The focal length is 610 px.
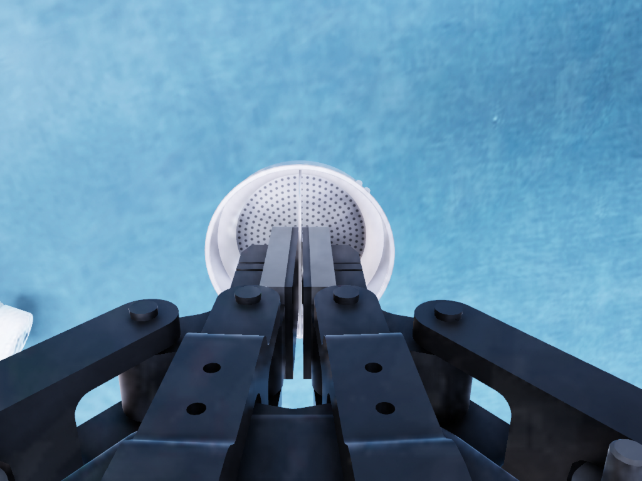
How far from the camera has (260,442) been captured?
0.264 ft

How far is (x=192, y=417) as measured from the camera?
0.08 m

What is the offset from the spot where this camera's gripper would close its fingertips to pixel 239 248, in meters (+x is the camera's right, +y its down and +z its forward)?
(-0.019, -0.006, 0.025)

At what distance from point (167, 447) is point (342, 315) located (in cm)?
4.8

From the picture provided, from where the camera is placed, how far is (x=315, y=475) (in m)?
0.07

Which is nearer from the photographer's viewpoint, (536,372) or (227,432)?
(227,432)

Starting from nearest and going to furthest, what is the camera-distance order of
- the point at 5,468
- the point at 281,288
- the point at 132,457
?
the point at 132,457 → the point at 5,468 → the point at 281,288

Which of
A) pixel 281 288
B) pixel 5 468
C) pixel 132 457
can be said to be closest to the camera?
pixel 132 457

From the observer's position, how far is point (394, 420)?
0.08 m

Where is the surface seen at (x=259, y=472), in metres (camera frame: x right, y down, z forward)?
(-0.008, 0.029, 0.075)

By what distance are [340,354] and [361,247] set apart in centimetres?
9.2

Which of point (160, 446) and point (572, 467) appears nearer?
point (160, 446)

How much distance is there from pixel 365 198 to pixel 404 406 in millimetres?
98

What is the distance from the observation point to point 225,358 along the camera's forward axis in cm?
8.8

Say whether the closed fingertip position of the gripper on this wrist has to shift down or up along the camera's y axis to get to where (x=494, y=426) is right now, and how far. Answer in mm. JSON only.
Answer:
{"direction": "down", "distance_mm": 26}

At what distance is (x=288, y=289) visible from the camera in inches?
4.82

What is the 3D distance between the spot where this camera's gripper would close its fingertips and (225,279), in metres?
0.03

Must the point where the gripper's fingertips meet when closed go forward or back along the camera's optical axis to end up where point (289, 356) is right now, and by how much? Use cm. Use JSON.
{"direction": "back", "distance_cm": 2.6}

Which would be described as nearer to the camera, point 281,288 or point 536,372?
point 536,372

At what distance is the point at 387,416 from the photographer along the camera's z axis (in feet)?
0.25

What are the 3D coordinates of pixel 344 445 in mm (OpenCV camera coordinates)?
(3, 24, 71)

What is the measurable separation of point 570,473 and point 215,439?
2.10 inches

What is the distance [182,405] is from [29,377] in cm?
2.9

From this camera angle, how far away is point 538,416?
3.60 inches

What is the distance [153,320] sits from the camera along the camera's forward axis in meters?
0.11

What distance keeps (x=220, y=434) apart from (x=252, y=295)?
42 millimetres

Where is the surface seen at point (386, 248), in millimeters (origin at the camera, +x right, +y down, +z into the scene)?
(18, 2, 170)
